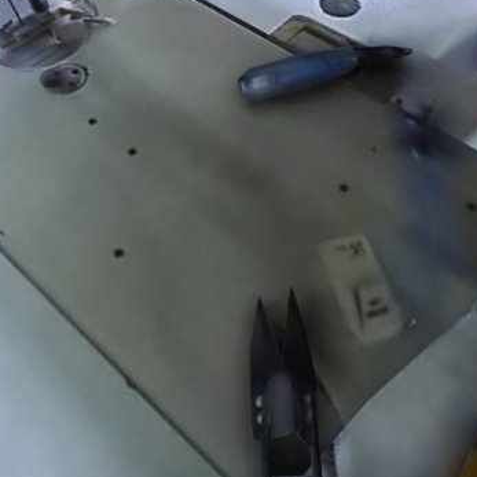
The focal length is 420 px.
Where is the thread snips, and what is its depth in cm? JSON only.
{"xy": [270, 375], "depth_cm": 15.1}
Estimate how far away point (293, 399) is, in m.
0.146
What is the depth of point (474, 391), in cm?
15.3
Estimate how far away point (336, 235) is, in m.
0.186
